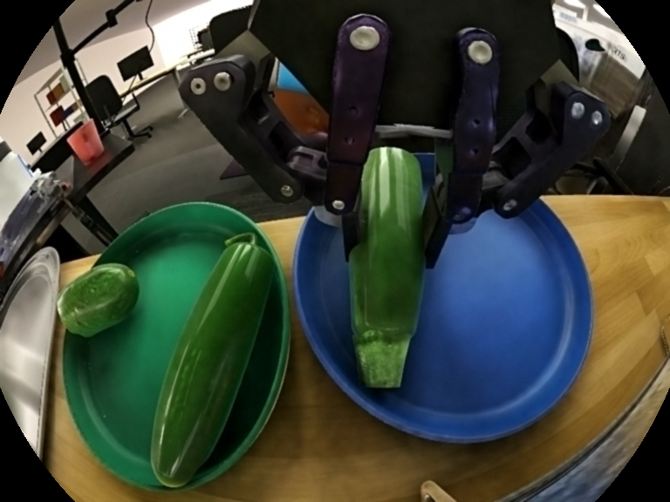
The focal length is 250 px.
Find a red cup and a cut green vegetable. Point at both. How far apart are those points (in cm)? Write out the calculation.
Red cup: pixel (85, 135), depth ≈ 29.8 cm
Cut green vegetable: pixel (393, 182), depth ≈ 12.0 cm
Offset in the image plane ≈ 60.5 cm
Depth offset = 29.8 − 12.0 = 17.8 cm
Distance = √(offset in the image plane² + depth offset²) = √(60.5² + 17.8²) = 63.1 cm
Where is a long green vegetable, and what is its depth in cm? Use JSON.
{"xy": [241, 276], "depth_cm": 10.0}
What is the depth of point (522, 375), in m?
0.09
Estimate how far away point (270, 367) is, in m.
0.11
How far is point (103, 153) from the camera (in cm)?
36.3
